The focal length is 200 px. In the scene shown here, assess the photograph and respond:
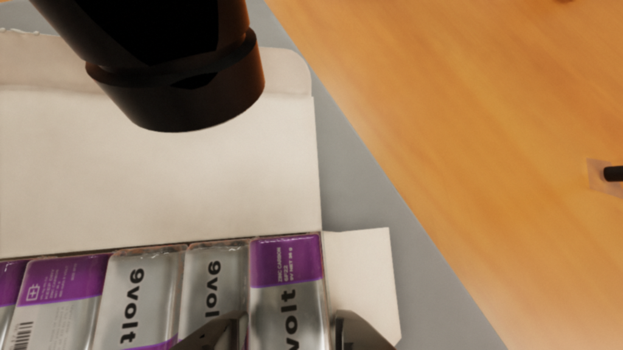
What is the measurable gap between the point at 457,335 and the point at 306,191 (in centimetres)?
11.0

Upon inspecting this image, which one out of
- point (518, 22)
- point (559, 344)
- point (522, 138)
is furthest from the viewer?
point (518, 22)

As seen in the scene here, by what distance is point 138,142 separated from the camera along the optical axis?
63 mm

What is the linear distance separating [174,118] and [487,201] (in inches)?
6.51

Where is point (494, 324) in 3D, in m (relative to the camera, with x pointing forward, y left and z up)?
(0.106, -0.096, -0.079)

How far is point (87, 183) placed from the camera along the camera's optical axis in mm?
60

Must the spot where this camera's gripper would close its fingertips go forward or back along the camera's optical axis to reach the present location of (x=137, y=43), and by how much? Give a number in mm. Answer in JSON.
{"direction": "back", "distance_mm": 43}

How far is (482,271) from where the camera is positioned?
0.374 ft

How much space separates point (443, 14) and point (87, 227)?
26.1 cm

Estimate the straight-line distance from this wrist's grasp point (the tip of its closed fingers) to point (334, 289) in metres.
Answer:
0.013

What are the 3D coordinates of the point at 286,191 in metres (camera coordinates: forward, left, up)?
(0.069, 0.009, -0.006)

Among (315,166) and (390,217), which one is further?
(390,217)

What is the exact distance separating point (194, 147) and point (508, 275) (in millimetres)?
171

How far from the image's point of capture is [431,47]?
0.525 ft

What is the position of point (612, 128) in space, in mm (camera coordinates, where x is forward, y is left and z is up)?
(161, -239, 37)

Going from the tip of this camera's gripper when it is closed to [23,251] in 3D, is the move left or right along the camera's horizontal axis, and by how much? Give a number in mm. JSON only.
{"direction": "left", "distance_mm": 78}

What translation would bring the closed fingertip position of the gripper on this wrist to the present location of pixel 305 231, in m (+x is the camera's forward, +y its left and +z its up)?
(0.006, -0.001, 0.025)

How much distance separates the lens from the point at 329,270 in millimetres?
68

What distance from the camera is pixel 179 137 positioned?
0.214 ft

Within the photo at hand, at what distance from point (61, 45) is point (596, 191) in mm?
281

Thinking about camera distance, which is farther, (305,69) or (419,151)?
(419,151)

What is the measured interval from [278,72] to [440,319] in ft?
0.444

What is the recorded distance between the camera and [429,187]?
12.5 cm

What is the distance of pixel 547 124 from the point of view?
6.01 inches

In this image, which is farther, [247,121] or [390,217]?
[390,217]

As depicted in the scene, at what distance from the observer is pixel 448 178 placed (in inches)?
5.04

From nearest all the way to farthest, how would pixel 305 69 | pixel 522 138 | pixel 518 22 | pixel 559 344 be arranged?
pixel 305 69 → pixel 559 344 → pixel 522 138 → pixel 518 22
